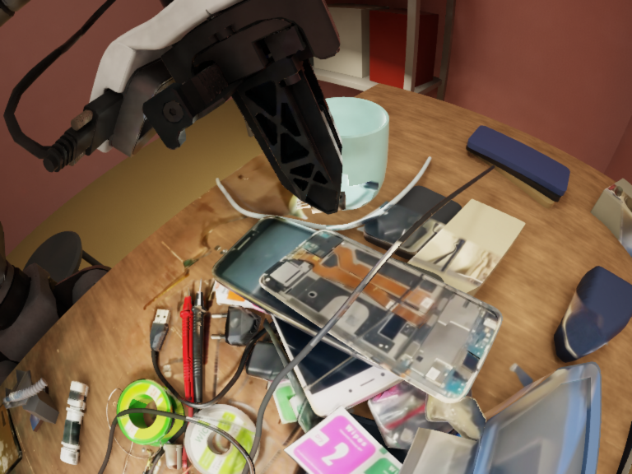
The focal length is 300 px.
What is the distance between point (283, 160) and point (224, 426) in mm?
169

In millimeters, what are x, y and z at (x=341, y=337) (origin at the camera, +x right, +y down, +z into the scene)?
(15, 57, 160)

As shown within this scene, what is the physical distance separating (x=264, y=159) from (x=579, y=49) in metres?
1.182

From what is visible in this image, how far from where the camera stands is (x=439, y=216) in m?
0.265

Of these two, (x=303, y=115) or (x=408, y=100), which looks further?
(x=408, y=100)

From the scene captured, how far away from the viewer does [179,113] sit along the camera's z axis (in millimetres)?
64

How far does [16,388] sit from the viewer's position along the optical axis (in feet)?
0.433

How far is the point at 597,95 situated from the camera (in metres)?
0.646

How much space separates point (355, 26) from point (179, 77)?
1.150m

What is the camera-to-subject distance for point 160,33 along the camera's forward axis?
71 mm

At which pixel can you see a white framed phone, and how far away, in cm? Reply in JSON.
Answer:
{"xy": [346, 382], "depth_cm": 16.3}

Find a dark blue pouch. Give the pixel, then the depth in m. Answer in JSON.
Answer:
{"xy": [606, 313], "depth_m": 0.144}

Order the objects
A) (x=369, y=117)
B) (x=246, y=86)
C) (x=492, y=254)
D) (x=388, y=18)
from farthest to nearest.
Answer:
(x=388, y=18) → (x=369, y=117) → (x=492, y=254) → (x=246, y=86)

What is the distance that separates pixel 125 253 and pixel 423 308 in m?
1.513

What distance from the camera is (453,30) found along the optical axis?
0.928 metres

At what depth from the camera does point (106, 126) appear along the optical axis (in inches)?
3.60

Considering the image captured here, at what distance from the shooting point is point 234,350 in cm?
20.8

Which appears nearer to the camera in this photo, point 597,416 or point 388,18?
point 597,416

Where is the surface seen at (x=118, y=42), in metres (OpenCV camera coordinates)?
(-0.070, -0.069, 0.073)
